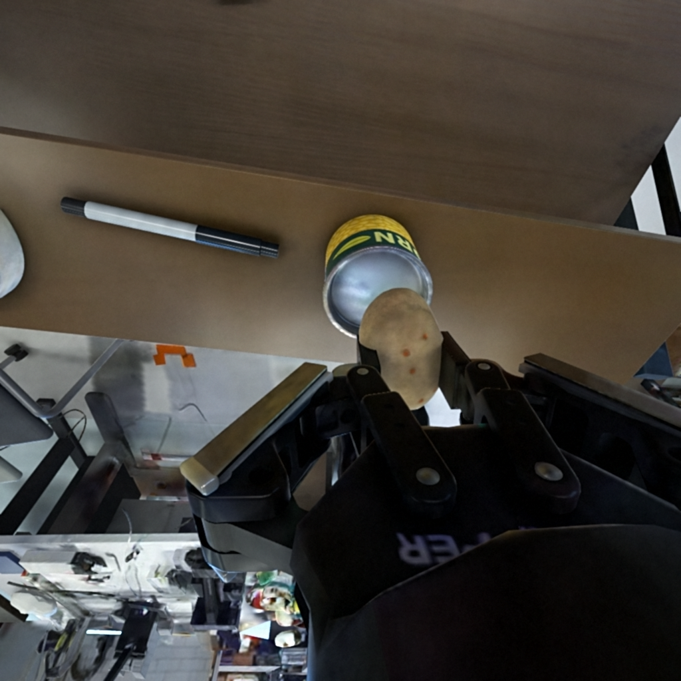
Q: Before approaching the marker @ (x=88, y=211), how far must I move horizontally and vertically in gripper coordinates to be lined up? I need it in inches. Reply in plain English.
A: Go 7.4 in left and 2.4 in up.
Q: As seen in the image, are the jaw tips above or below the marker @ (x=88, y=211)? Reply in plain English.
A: In the image, the jaw tips are below the marker @ (x=88, y=211).
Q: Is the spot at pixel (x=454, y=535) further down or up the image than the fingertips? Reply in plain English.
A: The spot at pixel (x=454, y=535) is further down in the image.
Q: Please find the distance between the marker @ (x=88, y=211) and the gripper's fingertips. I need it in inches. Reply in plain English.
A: 8.4 in.
